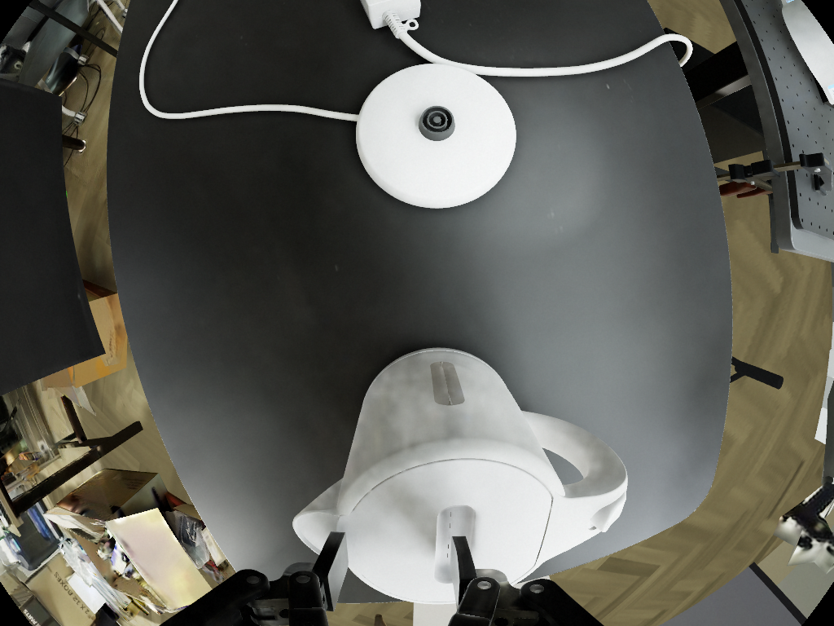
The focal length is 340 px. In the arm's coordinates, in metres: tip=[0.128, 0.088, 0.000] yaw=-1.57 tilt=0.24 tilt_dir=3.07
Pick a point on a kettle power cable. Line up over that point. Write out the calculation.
Kettle power cable: at (348, 116)
Going straight down, the gripper lands at: (400, 531)
Error right in the image: about -0.052 m
Error up in the image: about 0.263 m
Image right, in the arm's axes = (cos(yaw), sin(yaw)) = (cos(-1.57), sin(-1.57)) = (0.001, -1.000)
Image up, in the arm's axes = (-sin(yaw), cos(yaw)) = (1.000, 0.001)
Move = error right * image right + error up * image up = -0.052 * (0.001, -1.000) + 0.263 * (1.000, 0.001) = (0.263, 0.052) m
Goal = tip + move = (0.128, 0.088) + (0.263, 0.052) = (0.391, 0.140) m
Distance to move = sqrt(0.263^2 + 0.052^2) = 0.268 m
Lined up before the move (within 0.02 m)? 0.268 >= 0.02, so no
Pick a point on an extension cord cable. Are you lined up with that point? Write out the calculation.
Extension cord cable: at (498, 72)
Going straight down, the gripper lands at: (400, 531)
Error right in the image: about 0.080 m
Error up in the image: about 0.309 m
Image right, in the arm's axes = (cos(yaw), sin(yaw)) = (cos(-1.57), sin(-1.57)) = (0.001, -1.000)
Image up, in the arm's axes = (-sin(yaw), cos(yaw)) = (1.000, 0.001)
Move = error right * image right + error up * image up = 0.080 * (0.001, -1.000) + 0.309 * (1.000, 0.001) = (0.309, -0.080) m
Goal = tip + move = (0.128, 0.088) + (0.309, -0.080) = (0.437, 0.008) m
Distance to move = sqrt(0.309^2 + (-0.080)^2) = 0.319 m
Lined up (within 0.02 m)? 0.319 >= 0.02, so no
